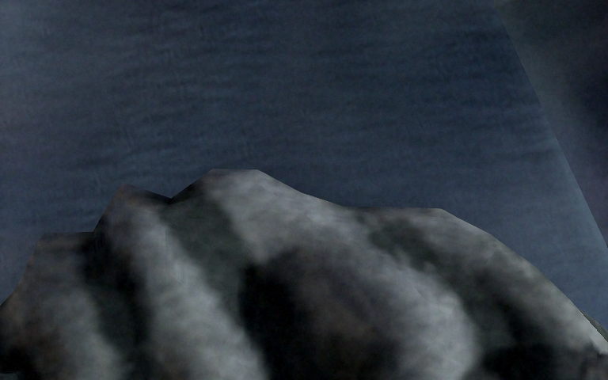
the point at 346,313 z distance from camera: 8 centimeters
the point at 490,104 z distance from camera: 16 centimeters
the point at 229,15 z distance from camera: 16 centimeters
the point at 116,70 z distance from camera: 15 centimeters
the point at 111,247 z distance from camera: 8 centimeters
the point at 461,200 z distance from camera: 15 centimeters
